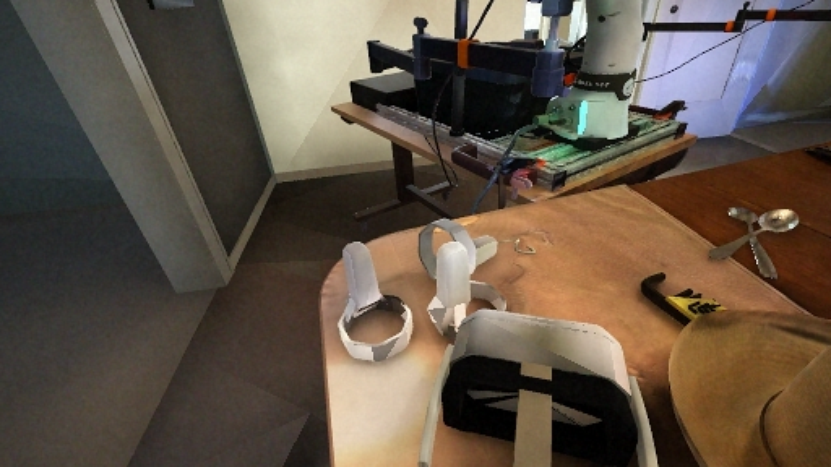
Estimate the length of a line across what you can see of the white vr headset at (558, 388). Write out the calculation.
True span: about 18.0 cm
Edges: (431, 388), (639, 388)
Span in the image = 639 - 431 = 208 px
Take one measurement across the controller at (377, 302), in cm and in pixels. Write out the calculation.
True span: about 7.8 cm
Edges: (346, 300), (405, 304)
Span in the image = sqrt((405 - 346)^2 + (304 - 300)^2) = 59 px
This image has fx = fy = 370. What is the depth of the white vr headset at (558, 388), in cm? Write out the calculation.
Distance from the camera = focal length * true span / span in the image = 370 * 18.0 / 208 = 32.0 cm
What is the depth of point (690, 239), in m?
0.608
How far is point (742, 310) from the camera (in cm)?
41.9
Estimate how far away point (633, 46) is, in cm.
77.4
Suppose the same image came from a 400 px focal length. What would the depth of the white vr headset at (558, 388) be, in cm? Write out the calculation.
Distance from the camera = focal length * true span / span in the image = 400 * 18.0 / 208 = 34.6 cm
